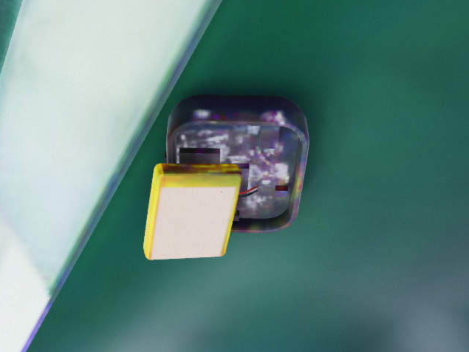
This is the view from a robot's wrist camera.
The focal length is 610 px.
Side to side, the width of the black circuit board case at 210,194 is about 5 centimeters.
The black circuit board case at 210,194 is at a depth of 18 centimeters.
